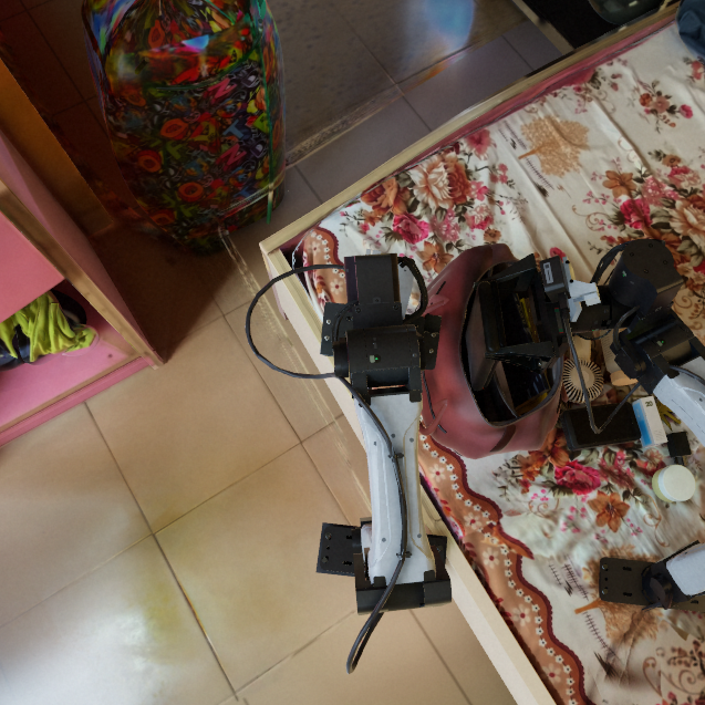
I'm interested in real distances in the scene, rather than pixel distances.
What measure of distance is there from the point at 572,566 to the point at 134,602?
3.051ft

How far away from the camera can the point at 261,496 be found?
147.1 centimetres

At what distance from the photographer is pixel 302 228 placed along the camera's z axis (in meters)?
1.250

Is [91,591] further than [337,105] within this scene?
No

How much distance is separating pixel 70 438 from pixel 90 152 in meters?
0.795

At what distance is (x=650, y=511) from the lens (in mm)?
1065

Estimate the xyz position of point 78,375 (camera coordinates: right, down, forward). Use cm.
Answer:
(-62.6, 5.4, 150.8)

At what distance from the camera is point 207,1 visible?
1.131m

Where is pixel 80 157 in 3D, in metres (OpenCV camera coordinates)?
(-0.732, -0.527, 1.790)

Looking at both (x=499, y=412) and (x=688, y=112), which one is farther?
(x=688, y=112)

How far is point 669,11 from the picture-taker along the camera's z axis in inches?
56.45

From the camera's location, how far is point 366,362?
0.587 meters

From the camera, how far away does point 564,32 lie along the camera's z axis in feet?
6.108

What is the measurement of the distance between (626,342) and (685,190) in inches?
28.32

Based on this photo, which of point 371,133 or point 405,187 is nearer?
point 405,187

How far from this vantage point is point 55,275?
1091 millimetres

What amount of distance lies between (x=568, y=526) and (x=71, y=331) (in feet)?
3.611

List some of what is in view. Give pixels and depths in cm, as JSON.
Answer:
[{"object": "colourful patterned bag", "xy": [205, 42], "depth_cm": 114.3}]
